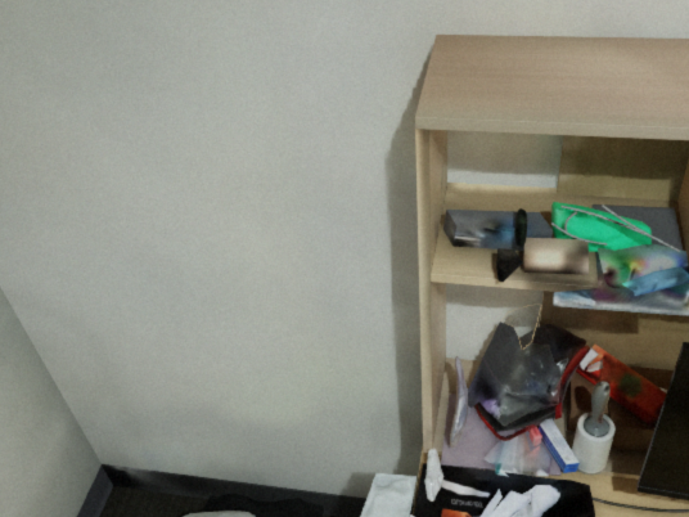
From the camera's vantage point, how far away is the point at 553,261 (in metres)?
1.141

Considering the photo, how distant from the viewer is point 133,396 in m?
2.049

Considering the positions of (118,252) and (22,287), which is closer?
(118,252)

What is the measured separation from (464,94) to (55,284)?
1.146m

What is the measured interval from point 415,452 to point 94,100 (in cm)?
115.4

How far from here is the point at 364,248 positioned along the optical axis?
151.2 centimetres

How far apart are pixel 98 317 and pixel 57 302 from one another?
3.96 inches

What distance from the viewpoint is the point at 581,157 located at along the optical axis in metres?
1.255

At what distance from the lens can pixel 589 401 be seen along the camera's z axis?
1472 mm

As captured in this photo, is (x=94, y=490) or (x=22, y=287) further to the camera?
(x=94, y=490)

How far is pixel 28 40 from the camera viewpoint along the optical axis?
4.374 ft

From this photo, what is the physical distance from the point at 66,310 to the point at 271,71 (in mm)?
895

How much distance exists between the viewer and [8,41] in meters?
1.344

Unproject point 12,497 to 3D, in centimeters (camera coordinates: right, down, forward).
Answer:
(-82.8, 59.5, 192.0)

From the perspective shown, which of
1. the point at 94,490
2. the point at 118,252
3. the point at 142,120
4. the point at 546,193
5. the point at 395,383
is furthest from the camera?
the point at 94,490

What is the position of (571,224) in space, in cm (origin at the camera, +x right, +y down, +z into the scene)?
(34.5, -5.2, 117.0)

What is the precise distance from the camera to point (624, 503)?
4.596 ft
